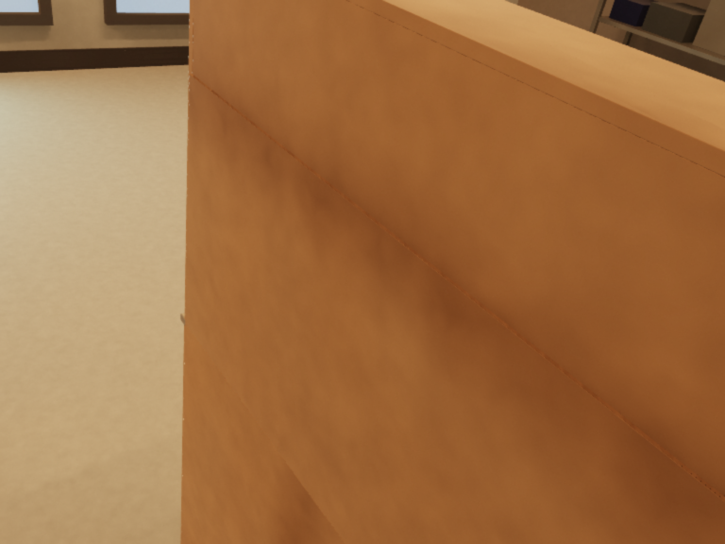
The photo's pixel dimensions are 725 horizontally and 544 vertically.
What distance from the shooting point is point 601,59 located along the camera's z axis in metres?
0.355

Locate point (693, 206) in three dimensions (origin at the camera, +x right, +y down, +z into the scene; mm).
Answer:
(134, -27, 270)

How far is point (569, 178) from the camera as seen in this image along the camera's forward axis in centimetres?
31.4

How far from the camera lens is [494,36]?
14.14 inches

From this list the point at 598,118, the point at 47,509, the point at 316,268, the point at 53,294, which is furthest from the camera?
the point at 53,294

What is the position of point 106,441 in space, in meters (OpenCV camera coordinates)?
(-0.565, 0.374, 1.465)

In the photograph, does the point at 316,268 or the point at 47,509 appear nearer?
the point at 316,268

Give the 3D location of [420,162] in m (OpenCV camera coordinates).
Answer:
(0.035, -0.065, 0.397)

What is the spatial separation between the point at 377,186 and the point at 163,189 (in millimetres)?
2164

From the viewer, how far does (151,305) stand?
1.881 meters

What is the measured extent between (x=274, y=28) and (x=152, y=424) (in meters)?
1.232

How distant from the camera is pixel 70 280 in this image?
1.919m

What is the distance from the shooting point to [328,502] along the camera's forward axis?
587 mm

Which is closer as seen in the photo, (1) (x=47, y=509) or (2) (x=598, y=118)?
(2) (x=598, y=118)

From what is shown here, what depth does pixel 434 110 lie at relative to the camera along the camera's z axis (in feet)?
1.238

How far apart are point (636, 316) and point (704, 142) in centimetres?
8.3

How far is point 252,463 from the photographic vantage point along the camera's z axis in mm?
711

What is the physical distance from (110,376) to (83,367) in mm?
74

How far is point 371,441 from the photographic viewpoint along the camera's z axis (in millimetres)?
505

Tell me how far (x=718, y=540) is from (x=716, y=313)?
0.102 meters

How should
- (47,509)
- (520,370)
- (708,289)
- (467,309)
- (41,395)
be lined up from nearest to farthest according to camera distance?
(708,289) < (520,370) < (467,309) < (47,509) < (41,395)

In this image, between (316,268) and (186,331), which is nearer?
(316,268)

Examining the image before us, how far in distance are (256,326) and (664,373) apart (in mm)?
406
